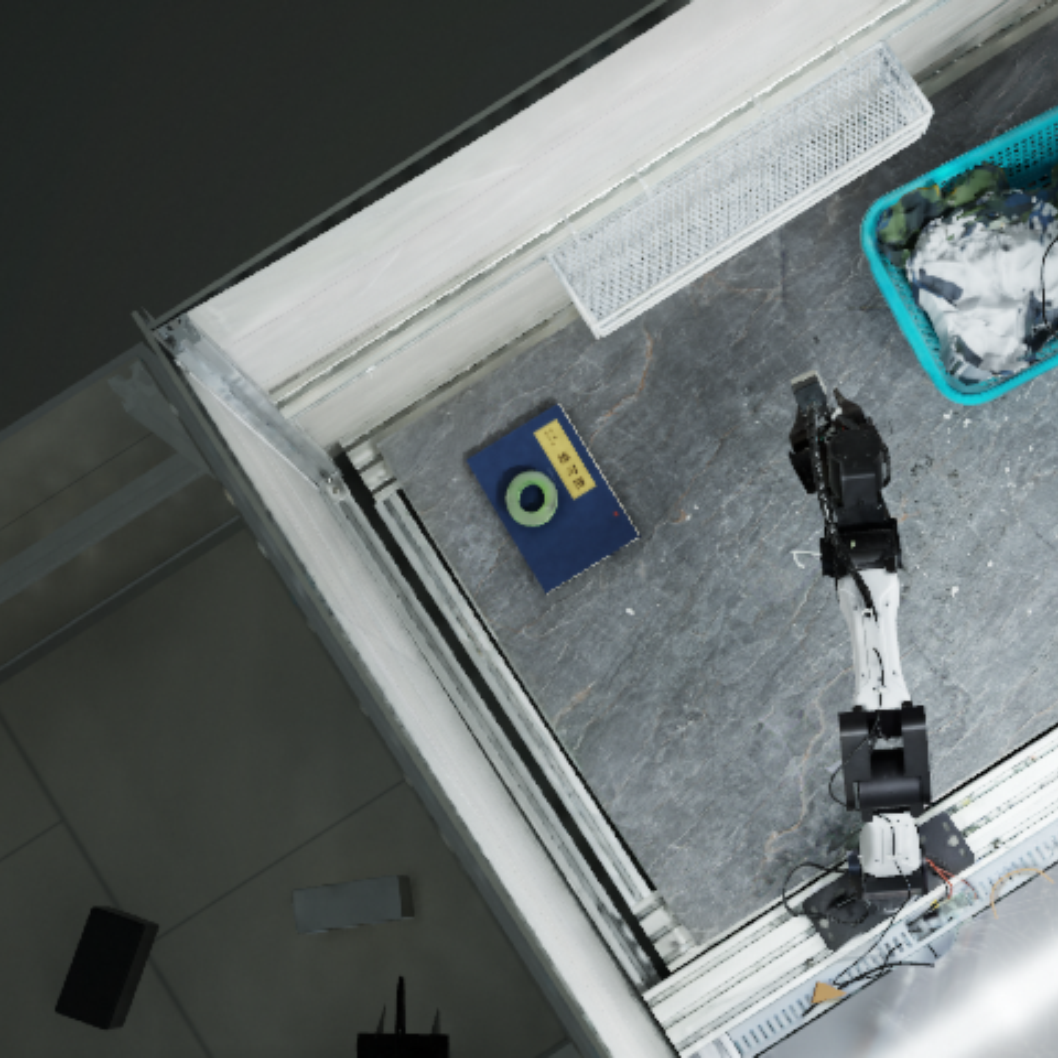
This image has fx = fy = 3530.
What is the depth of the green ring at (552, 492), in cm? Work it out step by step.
Physical span ≈ 6.3 cm
Opposite edges: (512, 517), (550, 479)
Span in the image = √((550 − 512)² + (517 − 479)²) = 54 px
Depth = focal length × physical span ÷ span in the image = 3530 × 6.3 ÷ 54 = 411.8 cm
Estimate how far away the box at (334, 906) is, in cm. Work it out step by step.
Physical span ≈ 14.4 cm
Opposite edges: (293, 912), (411, 895)
Span in the image = √((411 − 293)² + (912 − 895)²) = 119 px
Depth = focal length × physical span ÷ span in the image = 3530 × 14.4 ÷ 119 = 427.2 cm
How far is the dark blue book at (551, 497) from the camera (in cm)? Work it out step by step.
Physical span ≈ 18.5 cm
Opposite edges: (512, 432), (593, 566)
Span in the image = √((593 − 512)² + (566 − 432)²) = 157 px
Depth = focal length × physical span ÷ span in the image = 3530 × 18.5 ÷ 157 = 416.0 cm
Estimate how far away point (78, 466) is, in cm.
351.2
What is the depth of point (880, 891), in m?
3.966
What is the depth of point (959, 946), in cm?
407.7
